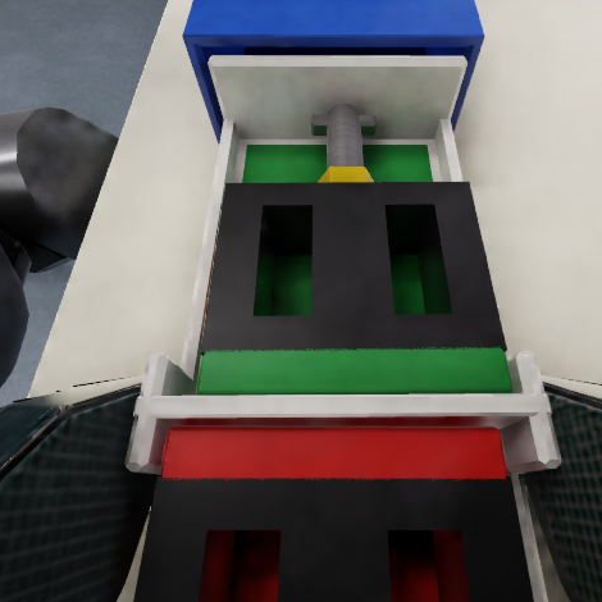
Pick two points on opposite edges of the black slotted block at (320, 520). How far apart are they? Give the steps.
Physical size ≈ 4.6 cm
Opposite edges: (148, 520), (518, 520)
Apparent size = 518 - 148 = 370 px
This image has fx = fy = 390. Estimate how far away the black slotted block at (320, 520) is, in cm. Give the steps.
Distance from the camera = focal length · physical size / apparent size = 390 · 4.6 / 370 = 4.8 cm
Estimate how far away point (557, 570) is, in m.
0.052
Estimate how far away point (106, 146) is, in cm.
26.8
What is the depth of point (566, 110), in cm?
11.9
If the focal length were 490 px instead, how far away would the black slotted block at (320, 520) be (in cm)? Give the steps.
Distance from the camera = focal length · physical size / apparent size = 490 · 4.6 / 370 = 6.1 cm
